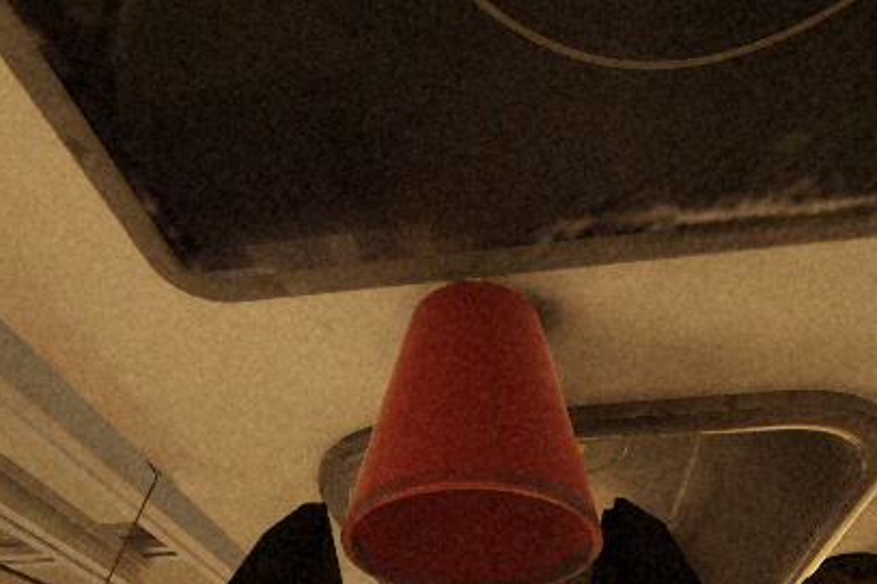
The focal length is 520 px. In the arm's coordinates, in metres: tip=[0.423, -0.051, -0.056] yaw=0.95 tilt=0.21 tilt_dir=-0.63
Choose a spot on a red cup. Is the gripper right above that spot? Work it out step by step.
Red cup: pixel (442, 494)
Spot straight below the gripper: (469, 464)
Error right in the picture ~ -0.006 m
Error up in the picture ~ 0.001 m
Picture right, in the arm's axes = (cos(yaw), sin(yaw)) = (cos(0.95), sin(0.95)) = (0.582, 0.813)
Picture up, in the arm's axes = (-sin(yaw), cos(yaw)) = (-0.813, 0.582)
Move = error right * picture right + error up * picture up = -0.006 * (0.582, 0.813) + 0.001 * (-0.813, 0.582) = (-0.004, -0.004) m
Goal = tip + move = (0.423, -0.051) + (-0.004, -0.004) = (0.419, -0.055) m
Distance to move = sqrt((-0.004)**2 + (-0.004)**2) = 0.006 m
Lined up (within 0.02 m)? 0.006 < 0.02, so yes
